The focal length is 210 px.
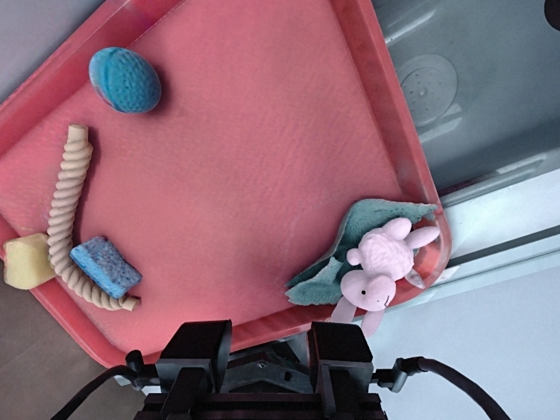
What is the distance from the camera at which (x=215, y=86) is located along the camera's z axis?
162 mm

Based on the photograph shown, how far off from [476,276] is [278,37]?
0.248 metres

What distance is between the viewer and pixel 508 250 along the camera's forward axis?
169 millimetres

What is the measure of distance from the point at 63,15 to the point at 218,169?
0.470 feet

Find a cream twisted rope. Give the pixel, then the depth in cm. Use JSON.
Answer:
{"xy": [83, 151], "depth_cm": 17.7}

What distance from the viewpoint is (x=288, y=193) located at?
7.10 inches

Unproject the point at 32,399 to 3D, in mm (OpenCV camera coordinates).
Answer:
(-283, 217, 240)

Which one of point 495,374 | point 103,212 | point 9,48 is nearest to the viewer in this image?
point 9,48

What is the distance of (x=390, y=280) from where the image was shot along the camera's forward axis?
0.140 m

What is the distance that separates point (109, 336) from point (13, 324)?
10.5cm

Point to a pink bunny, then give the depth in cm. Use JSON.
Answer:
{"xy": [389, 260], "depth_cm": 14.7}

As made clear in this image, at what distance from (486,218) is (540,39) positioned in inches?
6.43

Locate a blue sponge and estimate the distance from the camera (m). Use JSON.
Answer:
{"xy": [121, 274], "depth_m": 0.215}

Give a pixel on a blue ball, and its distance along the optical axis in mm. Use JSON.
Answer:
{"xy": [128, 79], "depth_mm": 135}

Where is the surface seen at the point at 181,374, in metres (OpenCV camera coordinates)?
(-0.043, 0.071, 0.091)

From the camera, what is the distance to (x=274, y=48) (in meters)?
0.150

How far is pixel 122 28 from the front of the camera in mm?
151

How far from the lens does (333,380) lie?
0.089 metres

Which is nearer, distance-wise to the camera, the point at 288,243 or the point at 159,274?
the point at 288,243

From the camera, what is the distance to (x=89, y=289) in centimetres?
22.4

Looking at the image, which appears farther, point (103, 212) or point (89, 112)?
point (103, 212)
